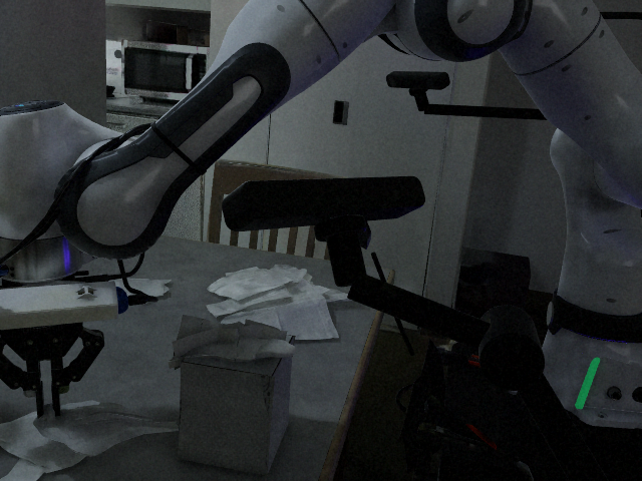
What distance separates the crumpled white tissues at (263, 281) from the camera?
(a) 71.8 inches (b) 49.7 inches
(b)
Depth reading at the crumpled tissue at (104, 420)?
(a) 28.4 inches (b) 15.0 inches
(a)
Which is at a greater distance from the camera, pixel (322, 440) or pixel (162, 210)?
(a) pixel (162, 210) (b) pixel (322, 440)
(b)
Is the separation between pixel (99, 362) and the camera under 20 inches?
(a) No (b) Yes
(a)
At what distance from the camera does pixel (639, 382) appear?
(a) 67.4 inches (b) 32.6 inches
(b)
